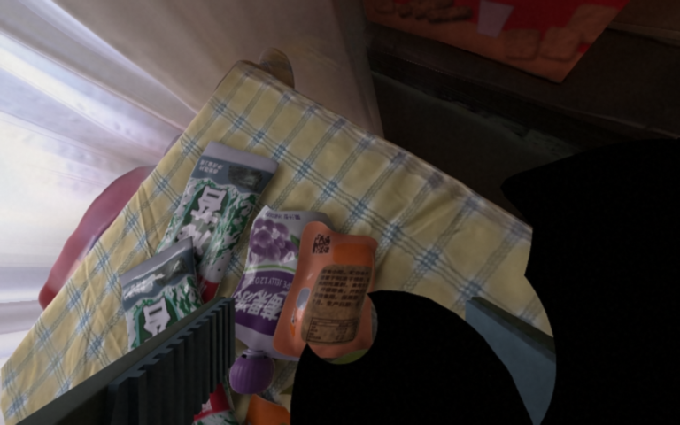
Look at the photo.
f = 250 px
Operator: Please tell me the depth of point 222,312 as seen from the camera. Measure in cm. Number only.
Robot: 8.4
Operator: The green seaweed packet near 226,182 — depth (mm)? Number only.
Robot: 210
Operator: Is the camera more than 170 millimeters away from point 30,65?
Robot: Yes.
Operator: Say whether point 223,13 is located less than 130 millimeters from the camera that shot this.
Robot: No.
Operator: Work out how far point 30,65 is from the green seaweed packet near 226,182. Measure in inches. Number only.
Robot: 10.9
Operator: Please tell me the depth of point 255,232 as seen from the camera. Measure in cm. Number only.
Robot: 18.1
